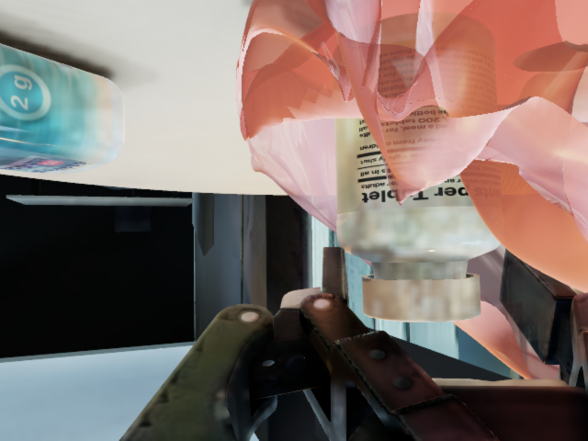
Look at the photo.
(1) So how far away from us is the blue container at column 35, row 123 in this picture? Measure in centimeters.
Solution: 16.4 centimeters from the camera.
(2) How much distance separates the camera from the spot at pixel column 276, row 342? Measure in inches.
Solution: It's roughly 4.5 inches from the lens.
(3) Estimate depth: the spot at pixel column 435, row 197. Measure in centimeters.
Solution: About 13.5 centimeters from the camera.
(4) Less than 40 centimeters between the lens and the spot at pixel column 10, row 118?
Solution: yes
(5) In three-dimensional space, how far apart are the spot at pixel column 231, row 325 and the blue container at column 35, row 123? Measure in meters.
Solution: Roughly 0.108 meters.
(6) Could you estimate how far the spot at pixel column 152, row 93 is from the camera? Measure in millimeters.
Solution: Roughly 224 millimeters.
